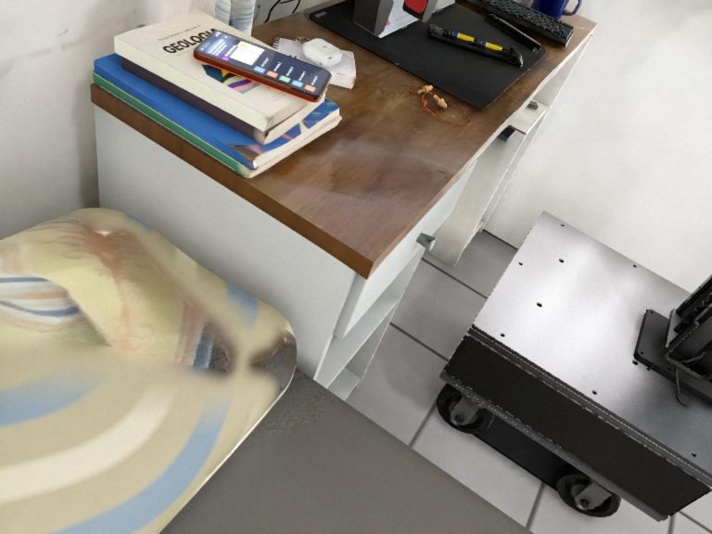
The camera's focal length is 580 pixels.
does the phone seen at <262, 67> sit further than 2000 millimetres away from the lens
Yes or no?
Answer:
no
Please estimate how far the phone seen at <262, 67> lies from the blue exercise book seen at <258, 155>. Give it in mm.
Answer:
roughly 133 millimetres
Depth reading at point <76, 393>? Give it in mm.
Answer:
roughly 518 millimetres
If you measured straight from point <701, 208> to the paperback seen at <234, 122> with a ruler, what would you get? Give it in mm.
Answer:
roughly 1475 millimetres
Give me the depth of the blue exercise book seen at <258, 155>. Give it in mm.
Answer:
roughly 691 millimetres
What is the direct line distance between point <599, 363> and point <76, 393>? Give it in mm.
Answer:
roughly 971 millimetres
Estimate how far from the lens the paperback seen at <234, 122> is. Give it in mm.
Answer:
roughly 711 millimetres
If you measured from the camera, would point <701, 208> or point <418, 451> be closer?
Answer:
point <418, 451>
